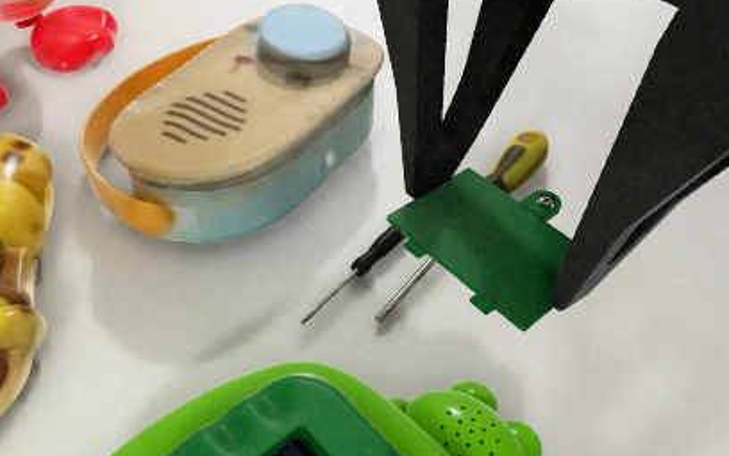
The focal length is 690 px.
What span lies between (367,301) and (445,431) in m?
0.082

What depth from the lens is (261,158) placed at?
25.8 cm

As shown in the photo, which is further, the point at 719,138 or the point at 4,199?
the point at 4,199

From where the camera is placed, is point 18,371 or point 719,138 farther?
point 18,371

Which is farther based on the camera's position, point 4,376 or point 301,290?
point 301,290

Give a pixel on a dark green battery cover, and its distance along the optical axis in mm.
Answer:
(513,251), 172 mm

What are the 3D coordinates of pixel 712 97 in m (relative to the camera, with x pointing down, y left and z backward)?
(-0.019, -0.052, -0.100)

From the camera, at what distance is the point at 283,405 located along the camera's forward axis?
0.175 m

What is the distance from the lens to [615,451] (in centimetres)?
23.4

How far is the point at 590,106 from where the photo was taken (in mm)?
379

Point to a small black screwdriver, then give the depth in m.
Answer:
(390, 236), 0.283 m

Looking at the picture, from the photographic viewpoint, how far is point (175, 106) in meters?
0.281

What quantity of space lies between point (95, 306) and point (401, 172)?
144mm

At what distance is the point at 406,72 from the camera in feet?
0.504

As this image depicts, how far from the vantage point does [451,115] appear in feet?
0.589

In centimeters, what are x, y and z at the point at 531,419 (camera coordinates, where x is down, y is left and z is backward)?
(6.7, -5.9, -24.0)

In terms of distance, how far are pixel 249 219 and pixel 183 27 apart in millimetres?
170

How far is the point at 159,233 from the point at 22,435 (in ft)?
0.281

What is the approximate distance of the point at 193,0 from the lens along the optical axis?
41.5 cm
